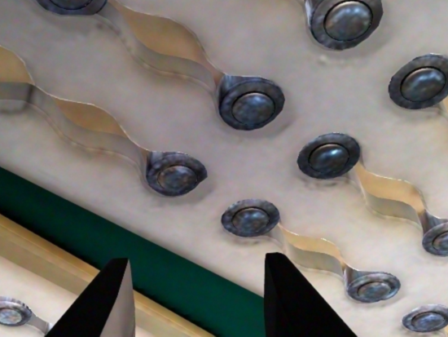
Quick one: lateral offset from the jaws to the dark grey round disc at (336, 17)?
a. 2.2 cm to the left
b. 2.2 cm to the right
b.

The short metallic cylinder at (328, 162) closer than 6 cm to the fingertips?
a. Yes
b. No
a.

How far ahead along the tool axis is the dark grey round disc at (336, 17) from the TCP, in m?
0.016 m

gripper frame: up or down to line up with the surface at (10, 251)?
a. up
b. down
b.

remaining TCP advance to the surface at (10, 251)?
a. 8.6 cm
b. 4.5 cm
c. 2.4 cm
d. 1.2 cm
b.

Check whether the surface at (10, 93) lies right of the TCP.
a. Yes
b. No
b.

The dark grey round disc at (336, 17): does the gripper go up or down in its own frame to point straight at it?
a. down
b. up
b.

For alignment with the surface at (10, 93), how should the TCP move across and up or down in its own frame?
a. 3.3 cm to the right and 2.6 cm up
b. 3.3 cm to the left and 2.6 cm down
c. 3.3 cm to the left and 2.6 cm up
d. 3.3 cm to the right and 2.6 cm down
c.

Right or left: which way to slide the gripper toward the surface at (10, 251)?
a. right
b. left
b.

